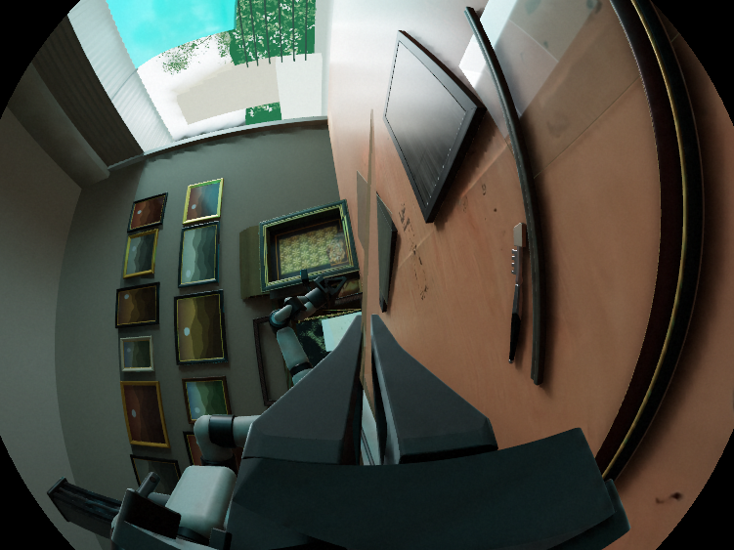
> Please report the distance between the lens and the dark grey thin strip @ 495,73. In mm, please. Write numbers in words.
two hundred thirty-one millimetres
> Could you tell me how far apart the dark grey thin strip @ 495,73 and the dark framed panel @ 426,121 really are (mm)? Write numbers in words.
one hundred ninety-six millimetres
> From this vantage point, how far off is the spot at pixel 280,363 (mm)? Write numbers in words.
one thousand five hundred twenty-three millimetres
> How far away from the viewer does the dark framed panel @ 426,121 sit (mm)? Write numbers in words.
four hundred nineteen millimetres
